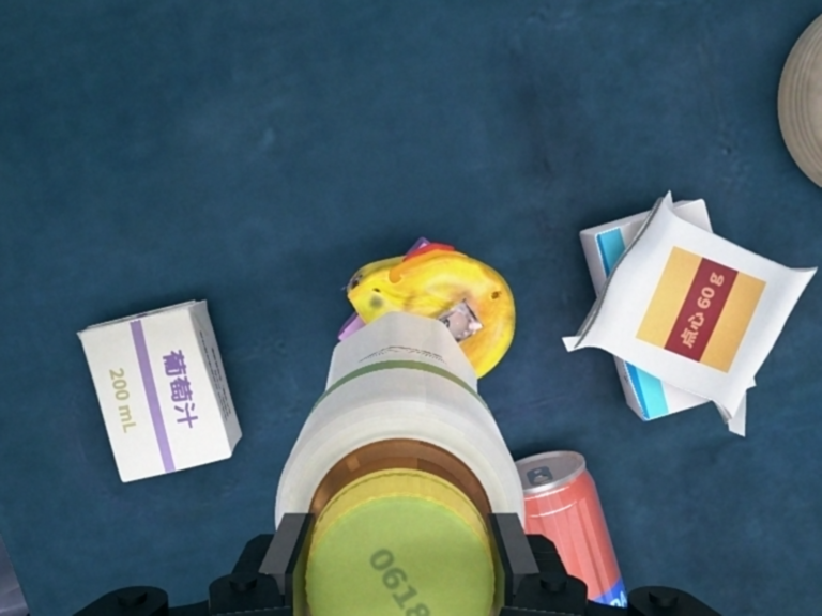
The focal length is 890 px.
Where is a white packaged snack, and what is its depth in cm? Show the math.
Location: (720, 308)
Endpoints: (613, 267), (772, 347)
Size in pixels = √((772 - 613)² + (347 - 267)²) = 178 px
Physical size ≈ 9.0 cm
Depth = focal length · physical size / size in pixels = 890 · 9.0 / 178 = 45.0 cm
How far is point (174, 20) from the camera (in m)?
0.50
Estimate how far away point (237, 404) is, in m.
0.53
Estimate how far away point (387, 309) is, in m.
0.43
